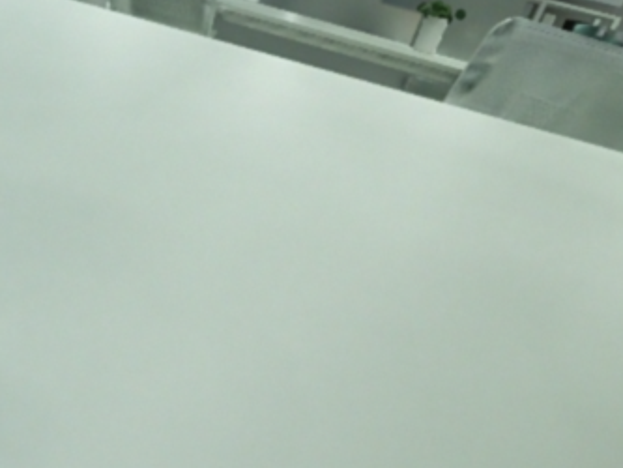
viewer distance to point (28,105) = 27.6 cm.
nearest pick (point (231,214), point (4,380)) = Point (4,380).
nearer item, point (255,176) vs point (515,397) = Point (515,397).
point (318,103) distance from lens = 57.4 cm.
point (416,244) distance from viewpoint = 28.4 cm.
point (4,380) distance from point (318,103) = 50.5 cm.
